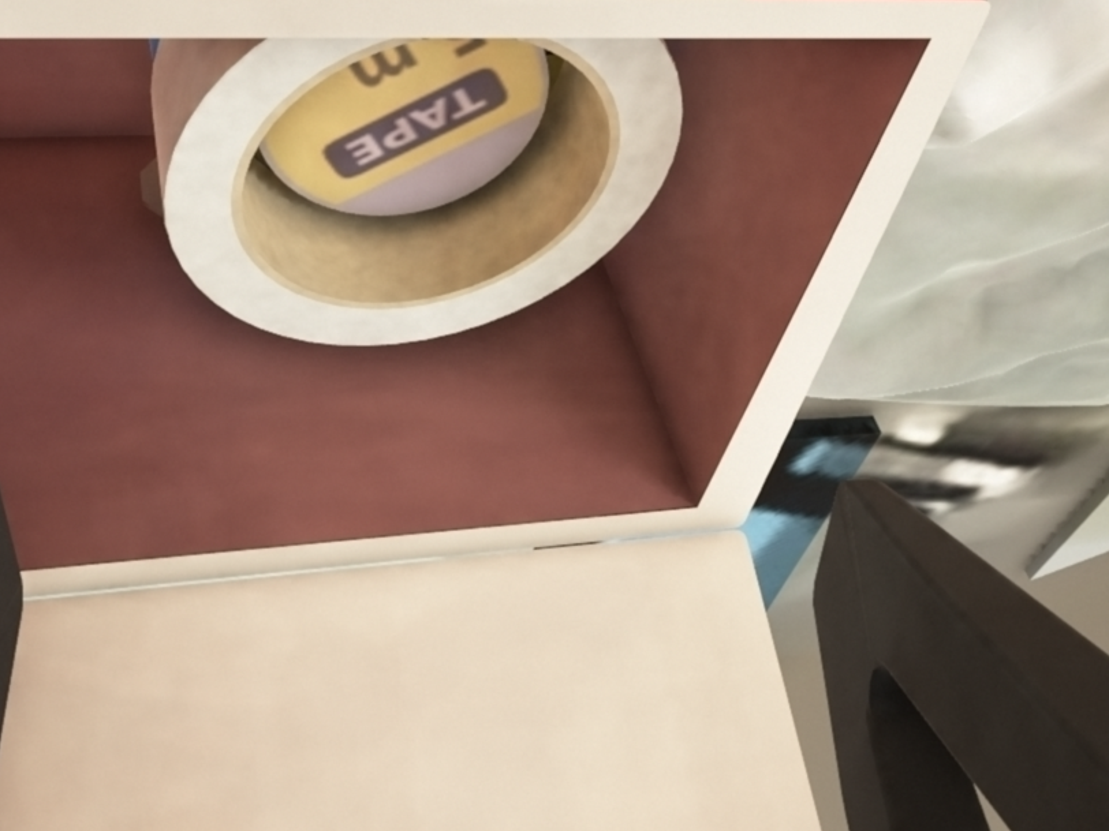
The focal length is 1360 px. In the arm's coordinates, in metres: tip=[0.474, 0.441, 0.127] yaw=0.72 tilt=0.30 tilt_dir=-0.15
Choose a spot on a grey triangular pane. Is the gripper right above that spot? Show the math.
Grey triangular pane: pixel (1090, 526)
Spot straight below the gripper: (305, 21)
Offset right in the picture: about 0.221 m
Offset up in the picture: about -0.243 m
Picture right, in the arm's axes = (cos(yaw), sin(yaw)) = (cos(0.72), sin(0.72)) = (0.752, 0.659)
Picture up, in the arm's axes = (-sin(yaw), cos(yaw)) = (-0.659, 0.752)
Move = offset right * picture right + offset up * picture up = 0.221 * (0.752, 0.659) + (-0.243) * (-0.659, 0.752) = (0.326, -0.037) m
Target = tip + move = (0.474, 0.441) + (0.326, -0.037) = (0.800, 0.404) m
Distance to move = sqrt(0.326^2 + (-0.037)^2) = 0.328 m
Lined up (within 0.02 m)? 0.328 >= 0.02, so no
